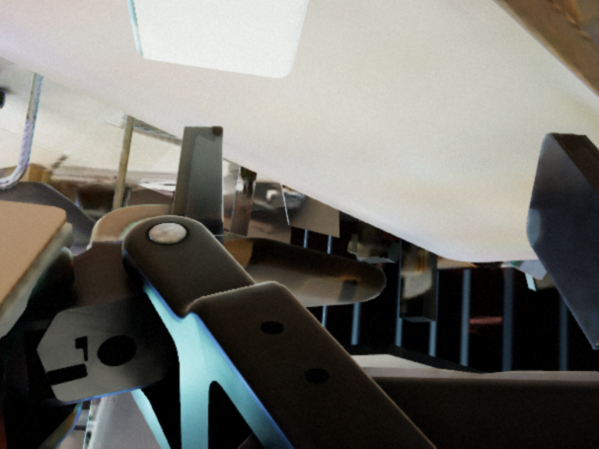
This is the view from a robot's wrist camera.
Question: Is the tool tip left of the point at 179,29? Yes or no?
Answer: no

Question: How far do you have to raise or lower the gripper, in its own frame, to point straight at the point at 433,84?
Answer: down 0.019 m

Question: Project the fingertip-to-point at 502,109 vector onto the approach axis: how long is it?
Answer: ~0.104 m

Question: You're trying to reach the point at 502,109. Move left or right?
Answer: right

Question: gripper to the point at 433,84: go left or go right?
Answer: right

